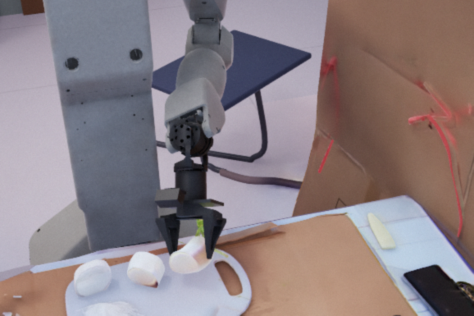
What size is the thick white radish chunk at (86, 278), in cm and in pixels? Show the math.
Real size ≈ 6.7 cm
Edge pixels: (73, 283), (110, 271)
Size in the image = √((110 − 73)² + (283 − 271)²) = 39 px
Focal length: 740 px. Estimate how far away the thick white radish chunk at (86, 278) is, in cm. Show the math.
Depth = focal length × real size / size in the image = 740 × 6.7 / 39 = 127.1 cm
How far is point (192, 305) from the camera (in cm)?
127.2
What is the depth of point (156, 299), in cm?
128.7
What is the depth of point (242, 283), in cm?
131.4
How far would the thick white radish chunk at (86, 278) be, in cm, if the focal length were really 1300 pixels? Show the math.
Depth = focal length × real size / size in the image = 1300 × 6.7 / 39 = 223.3 cm
